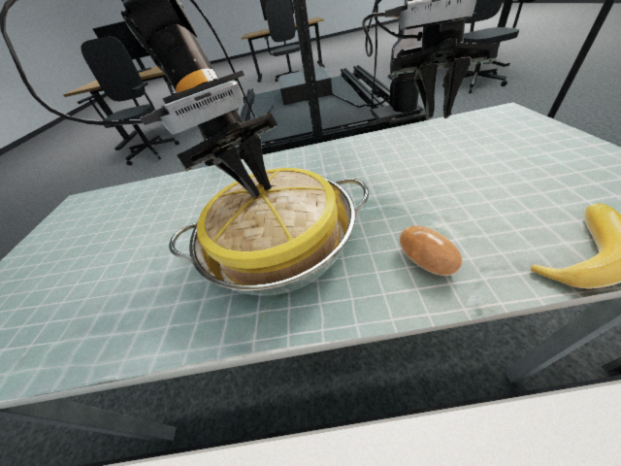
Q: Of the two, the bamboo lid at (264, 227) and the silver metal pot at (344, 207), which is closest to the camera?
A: The bamboo lid, by the look of it.
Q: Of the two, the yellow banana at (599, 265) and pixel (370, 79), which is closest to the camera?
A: The yellow banana at (599, 265), by the look of it.
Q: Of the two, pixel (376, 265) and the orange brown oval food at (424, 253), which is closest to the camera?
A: The orange brown oval food at (424, 253), by the look of it.
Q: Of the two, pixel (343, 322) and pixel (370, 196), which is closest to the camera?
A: Pixel (343, 322), by the look of it.
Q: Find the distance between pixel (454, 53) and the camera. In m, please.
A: Looks like 0.36 m.
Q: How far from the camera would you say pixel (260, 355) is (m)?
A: It's roughly 0.32 m from the lens.
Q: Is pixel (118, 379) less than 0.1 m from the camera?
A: No
